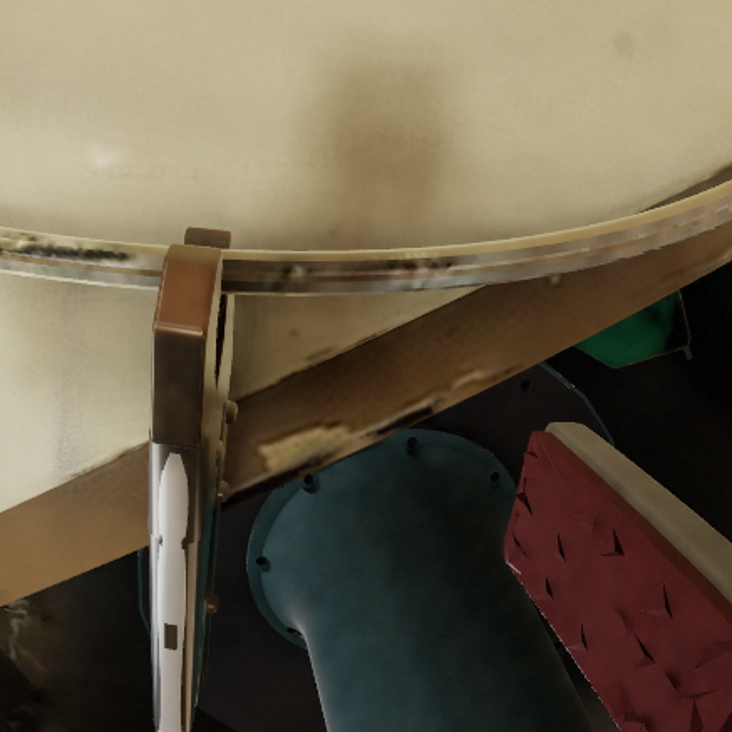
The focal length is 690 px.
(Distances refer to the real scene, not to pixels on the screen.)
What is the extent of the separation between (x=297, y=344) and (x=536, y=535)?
4.11 inches

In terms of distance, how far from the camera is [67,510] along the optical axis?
0.177 m

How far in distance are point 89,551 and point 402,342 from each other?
0.355ft

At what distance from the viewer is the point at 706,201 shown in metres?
0.147

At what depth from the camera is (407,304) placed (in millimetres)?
171

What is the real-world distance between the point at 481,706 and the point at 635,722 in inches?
12.85

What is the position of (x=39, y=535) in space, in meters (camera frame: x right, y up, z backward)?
(-0.093, -0.049, -0.178)

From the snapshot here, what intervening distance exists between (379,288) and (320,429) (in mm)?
64

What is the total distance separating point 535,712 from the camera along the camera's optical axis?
333mm

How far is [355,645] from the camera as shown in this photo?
0.411m

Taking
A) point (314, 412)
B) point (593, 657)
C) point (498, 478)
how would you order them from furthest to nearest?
point (498, 478), point (314, 412), point (593, 657)

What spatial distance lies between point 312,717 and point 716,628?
0.711 meters

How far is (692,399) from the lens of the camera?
0.953m

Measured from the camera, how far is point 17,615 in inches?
32.75

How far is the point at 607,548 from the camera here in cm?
5.8

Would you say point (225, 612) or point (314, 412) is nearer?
point (314, 412)

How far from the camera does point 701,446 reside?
39.04 inches

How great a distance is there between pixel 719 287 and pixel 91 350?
3.090 feet

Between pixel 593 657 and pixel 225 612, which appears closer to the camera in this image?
pixel 593 657

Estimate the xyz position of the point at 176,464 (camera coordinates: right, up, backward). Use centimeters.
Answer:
(-3.5, -1.9, -12.4)

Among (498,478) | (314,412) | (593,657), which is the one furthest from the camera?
(498,478)

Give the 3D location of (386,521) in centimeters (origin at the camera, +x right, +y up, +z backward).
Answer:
(1.6, -11.2, -49.0)

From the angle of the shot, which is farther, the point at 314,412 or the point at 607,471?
the point at 314,412
